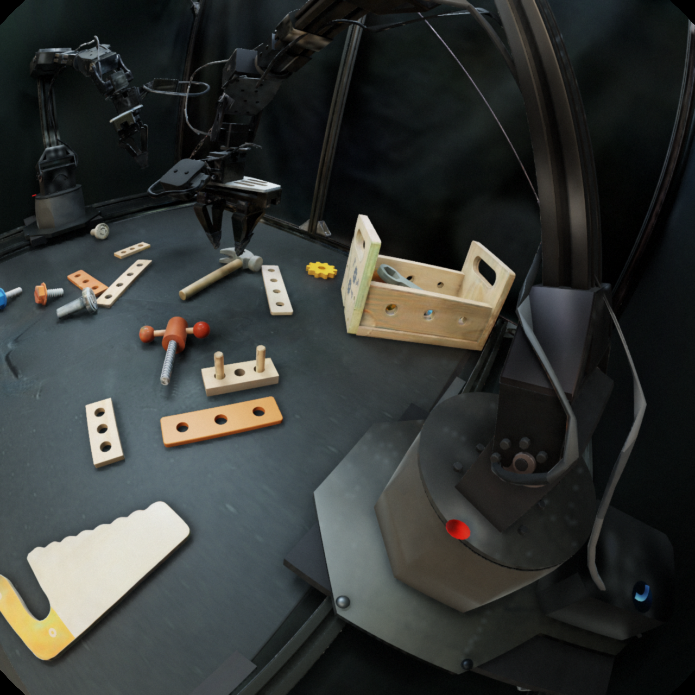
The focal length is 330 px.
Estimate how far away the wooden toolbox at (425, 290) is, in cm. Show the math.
Actual size ≈ 23.0 cm
Edges: (344, 271), (501, 308)
Size in the image = sqrt((501 - 344)^2 + (308 - 271)^2) = 161 px
Distance from the camera = focal length * actual size / size in the image = 330 * 23.0 / 161 = 47.1 cm
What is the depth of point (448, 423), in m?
0.179
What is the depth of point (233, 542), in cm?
19.1
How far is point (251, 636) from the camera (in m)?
0.140
